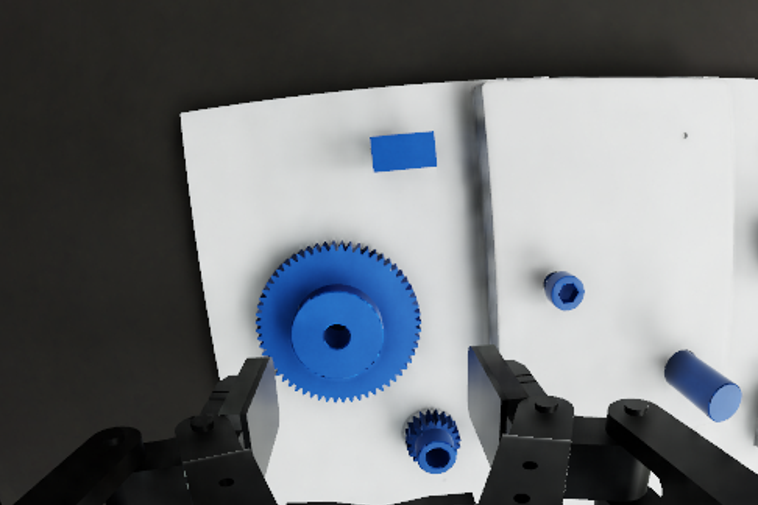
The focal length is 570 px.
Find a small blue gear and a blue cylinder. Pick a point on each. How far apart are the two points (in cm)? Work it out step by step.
Small blue gear: at (429, 444), depth: about 20.7 cm
Blue cylinder: at (702, 390), depth: about 18.2 cm
Gap across the image: about 10.3 cm
Depth gap = 20.7 - 18.2 = 2.5 cm
Distance = sqrt(gap across the image^2 + depth gap^2) = sqrt(10.3^2 + 2.5^2) = 10.6 cm
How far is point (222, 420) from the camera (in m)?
0.11
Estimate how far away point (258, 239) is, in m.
0.21
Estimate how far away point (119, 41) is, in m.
0.20
